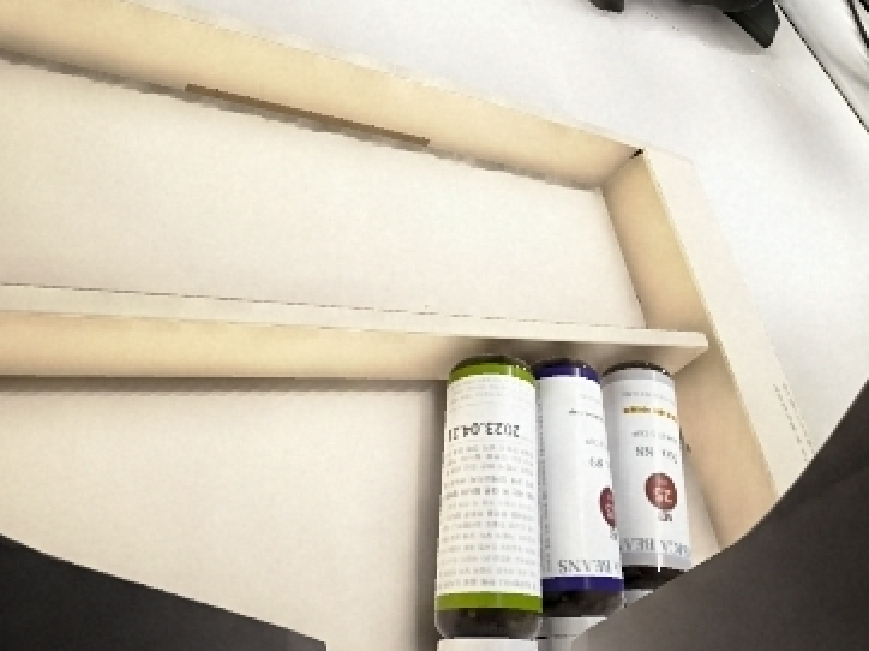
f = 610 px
* **width of the white bottle @ (500,431) in scene:** 22 mm
* **the white bottle @ (500,431) depth from viewpoint:** 146 mm
* **max dimension of the white bottle @ (500,431):** 63 mm
